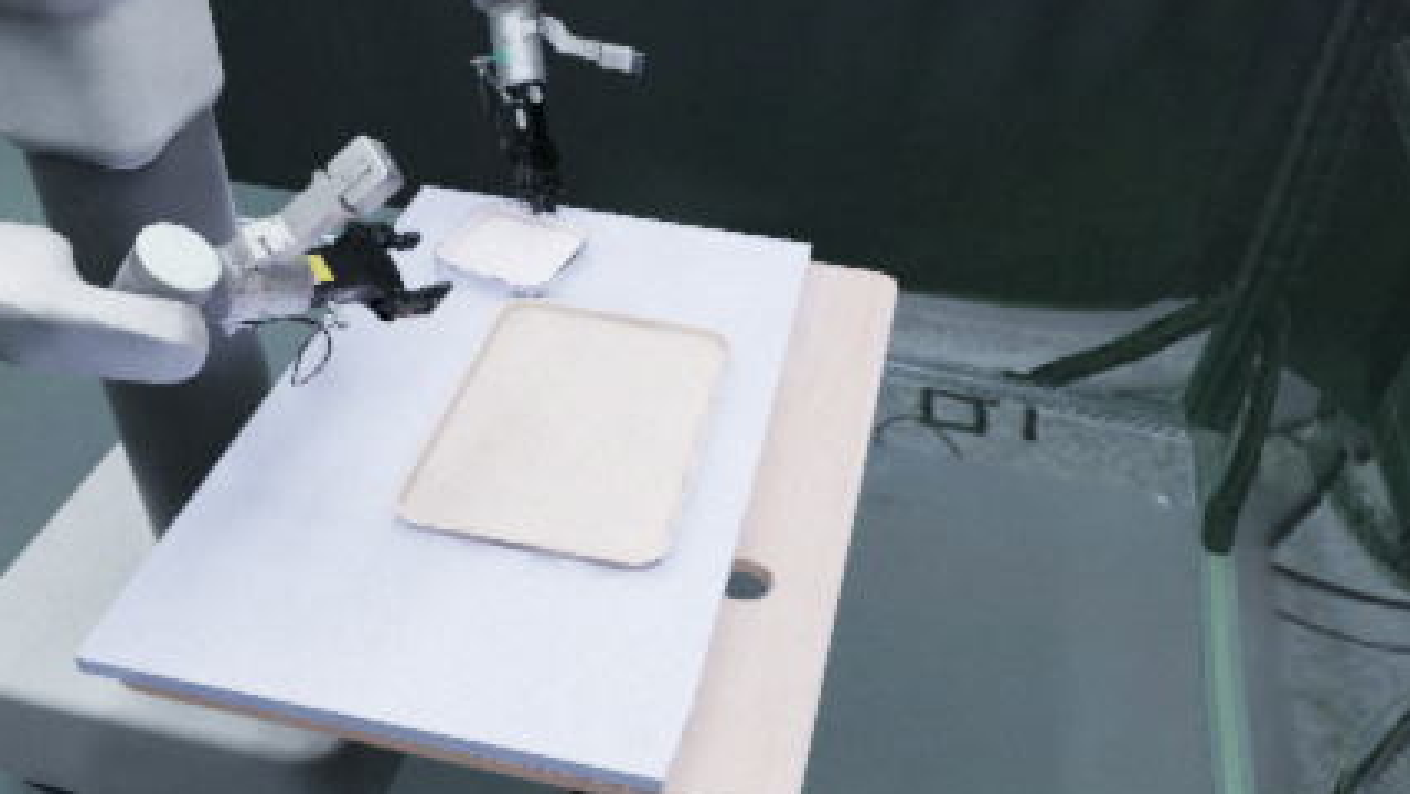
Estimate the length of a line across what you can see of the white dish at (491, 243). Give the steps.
Actual span ≈ 14.7 cm
Edges: (453, 230), (569, 263)
Span in the image = √((569 − 453)² + (263 − 230)²) = 121 px
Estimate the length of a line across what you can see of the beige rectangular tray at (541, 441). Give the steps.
Actual span ≈ 26.1 cm
Edges: (443, 405), (697, 456)
Span in the image = √((697 − 443)² + (456 − 405)²) = 259 px
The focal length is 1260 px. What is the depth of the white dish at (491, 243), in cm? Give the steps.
Distance from the camera = focal length × actual span / span in the image = 1260 × 14.7 / 121 = 153.1 cm
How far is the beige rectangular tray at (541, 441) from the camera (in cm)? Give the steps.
Distance from the camera = focal length × actual span / span in the image = 1260 × 26.1 / 259 = 127.0 cm
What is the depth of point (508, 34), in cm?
145.1
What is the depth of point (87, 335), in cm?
84.2
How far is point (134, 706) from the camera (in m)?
1.425
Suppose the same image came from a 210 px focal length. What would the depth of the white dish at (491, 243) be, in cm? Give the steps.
Distance from the camera = focal length × actual span / span in the image = 210 × 14.7 / 121 = 25.5 cm
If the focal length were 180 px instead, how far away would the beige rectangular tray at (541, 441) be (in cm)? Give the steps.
Distance from the camera = focal length × actual span / span in the image = 180 × 26.1 / 259 = 18.1 cm
